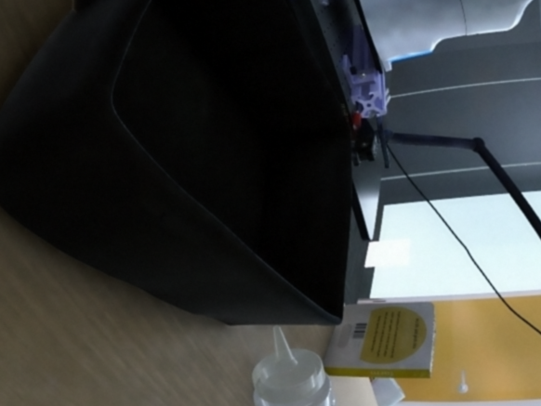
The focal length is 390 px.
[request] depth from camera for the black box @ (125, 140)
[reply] about 7.6 centimetres
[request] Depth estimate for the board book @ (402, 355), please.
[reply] about 31.2 centimetres
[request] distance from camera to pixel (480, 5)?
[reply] about 44.1 centimetres
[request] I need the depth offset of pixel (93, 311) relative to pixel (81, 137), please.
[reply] about 5.8 centimetres
